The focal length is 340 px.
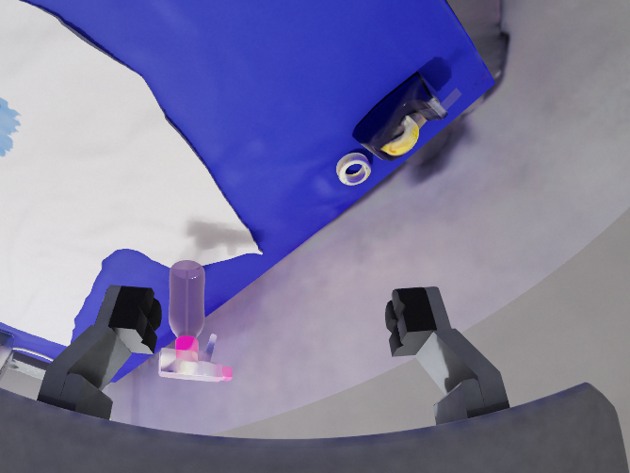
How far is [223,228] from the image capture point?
44.3 centimetres

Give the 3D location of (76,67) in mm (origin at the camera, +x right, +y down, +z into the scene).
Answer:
(-226, -160, 241)

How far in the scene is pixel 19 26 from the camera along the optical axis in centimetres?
18.8

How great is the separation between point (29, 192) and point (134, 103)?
0.204m

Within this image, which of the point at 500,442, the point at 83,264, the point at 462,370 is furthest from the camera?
the point at 83,264

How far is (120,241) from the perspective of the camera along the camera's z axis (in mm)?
421

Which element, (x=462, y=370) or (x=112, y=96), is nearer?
(x=462, y=370)

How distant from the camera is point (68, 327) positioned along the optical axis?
0.575 m

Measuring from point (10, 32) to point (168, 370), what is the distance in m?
0.409

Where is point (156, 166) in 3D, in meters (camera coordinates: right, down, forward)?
(-0.176, -0.077, 0.347)

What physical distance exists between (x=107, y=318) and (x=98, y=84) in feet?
0.941

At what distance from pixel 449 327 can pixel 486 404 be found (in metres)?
0.026

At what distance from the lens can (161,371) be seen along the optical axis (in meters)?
0.354

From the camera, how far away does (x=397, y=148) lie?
338 mm

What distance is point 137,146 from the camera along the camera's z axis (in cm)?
32.2

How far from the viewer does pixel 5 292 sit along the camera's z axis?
0.459 m

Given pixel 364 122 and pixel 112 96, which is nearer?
pixel 112 96
